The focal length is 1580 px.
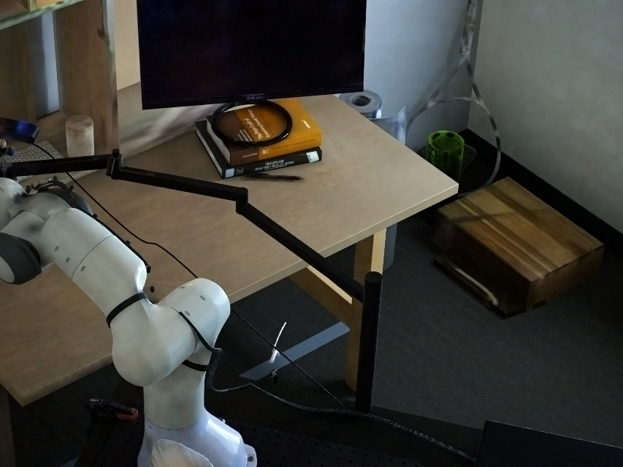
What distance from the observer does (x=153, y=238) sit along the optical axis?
361.0cm

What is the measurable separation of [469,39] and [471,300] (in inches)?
32.17

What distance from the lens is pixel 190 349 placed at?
2.79 m

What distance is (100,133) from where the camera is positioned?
3.83m

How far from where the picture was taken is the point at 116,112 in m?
3.75

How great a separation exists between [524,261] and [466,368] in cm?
39.8

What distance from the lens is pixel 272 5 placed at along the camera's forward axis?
364.9cm

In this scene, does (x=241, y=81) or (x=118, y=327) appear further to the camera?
(x=241, y=81)

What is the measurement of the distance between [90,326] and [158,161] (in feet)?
1.99

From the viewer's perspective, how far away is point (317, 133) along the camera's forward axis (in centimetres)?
383.7

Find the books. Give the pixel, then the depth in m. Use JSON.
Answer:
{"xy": [273, 163], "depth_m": 3.819}

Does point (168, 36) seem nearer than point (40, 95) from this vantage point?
Yes

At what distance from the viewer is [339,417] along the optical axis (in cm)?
319.9

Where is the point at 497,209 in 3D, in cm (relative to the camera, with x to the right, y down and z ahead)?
(56.4, -7.2, 480.9)

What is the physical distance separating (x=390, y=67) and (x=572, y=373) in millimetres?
1077

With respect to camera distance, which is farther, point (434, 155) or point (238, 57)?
point (434, 155)

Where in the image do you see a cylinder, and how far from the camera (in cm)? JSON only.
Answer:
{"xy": [80, 136], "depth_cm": 375.1}

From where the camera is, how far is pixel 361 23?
146.45 inches

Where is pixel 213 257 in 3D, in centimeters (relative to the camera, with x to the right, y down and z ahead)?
(-22.0, 5.5, 356.6)
